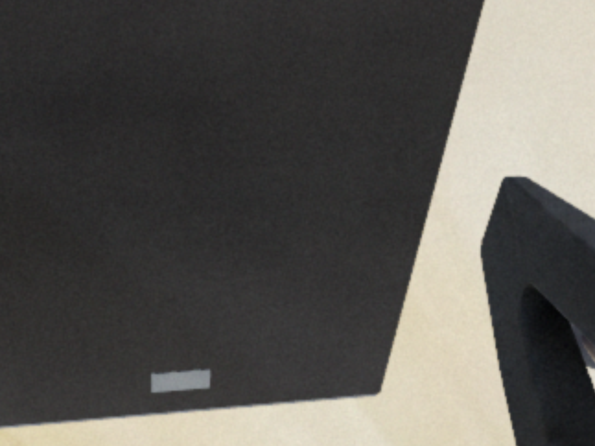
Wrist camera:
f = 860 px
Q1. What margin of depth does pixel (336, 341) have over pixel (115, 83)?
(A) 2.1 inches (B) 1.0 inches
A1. A

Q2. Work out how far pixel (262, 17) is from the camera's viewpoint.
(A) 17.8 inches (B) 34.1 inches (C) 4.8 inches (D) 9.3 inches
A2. C

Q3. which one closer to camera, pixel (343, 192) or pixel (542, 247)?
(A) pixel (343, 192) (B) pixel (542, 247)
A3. B

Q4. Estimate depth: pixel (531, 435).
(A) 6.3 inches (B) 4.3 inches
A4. B

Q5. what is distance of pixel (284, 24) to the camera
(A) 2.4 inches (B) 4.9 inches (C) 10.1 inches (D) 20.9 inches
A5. B

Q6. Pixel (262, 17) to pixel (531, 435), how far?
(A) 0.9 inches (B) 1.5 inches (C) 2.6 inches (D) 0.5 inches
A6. C

